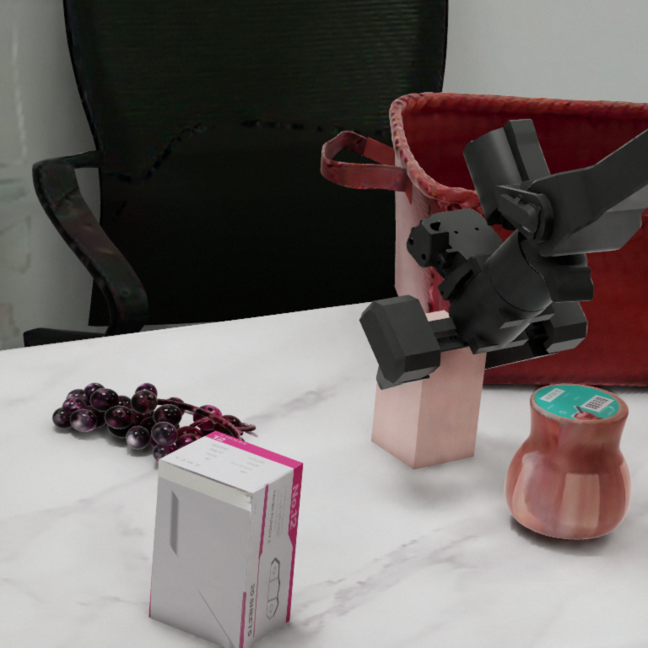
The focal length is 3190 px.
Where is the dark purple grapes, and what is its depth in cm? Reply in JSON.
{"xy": [124, 412], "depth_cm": 246.6}
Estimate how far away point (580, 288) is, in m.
2.332
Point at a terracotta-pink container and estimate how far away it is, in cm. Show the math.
Pixel: (562, 445)
Edge pixels: (567, 384), (567, 540)
Apparent size = 540 - 384 = 156 px
Actual size ≈ 12.0 cm
Distance from the camera = focal length · actual size / apparent size = 3190 · 12.0 / 156 = 245.4 cm
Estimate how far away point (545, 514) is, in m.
2.372
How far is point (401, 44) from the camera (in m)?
3.393
